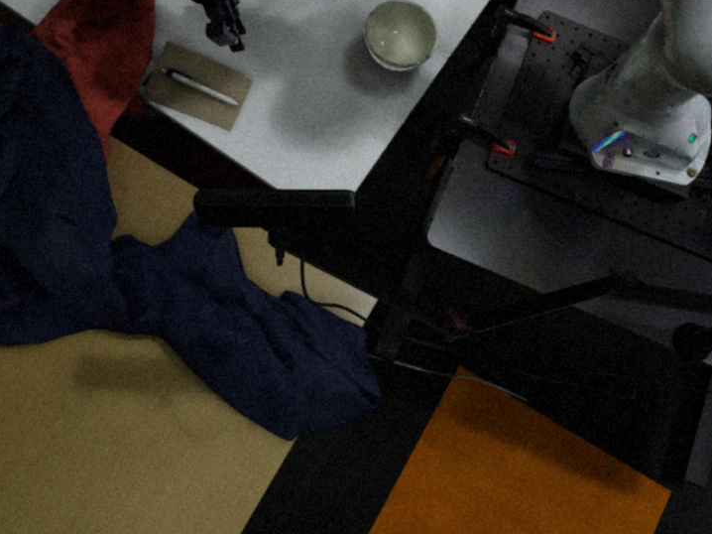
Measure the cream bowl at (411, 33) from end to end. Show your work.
True size ≈ 13.2 cm
Opposite edges: (366, 45), (435, 22)
Size in pixels = √((435 − 366)² + (45 − 22)²) = 73 px
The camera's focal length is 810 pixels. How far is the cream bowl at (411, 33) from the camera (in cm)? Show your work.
Depth = focal length × true size ÷ size in pixels = 810 × 13.2 ÷ 73 = 146.5 cm
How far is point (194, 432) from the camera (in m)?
1.259
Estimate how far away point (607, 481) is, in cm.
201.4
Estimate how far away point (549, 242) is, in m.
1.252
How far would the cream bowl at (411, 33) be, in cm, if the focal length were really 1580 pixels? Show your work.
Depth = focal length × true size ÷ size in pixels = 1580 × 13.2 ÷ 73 = 285.7 cm
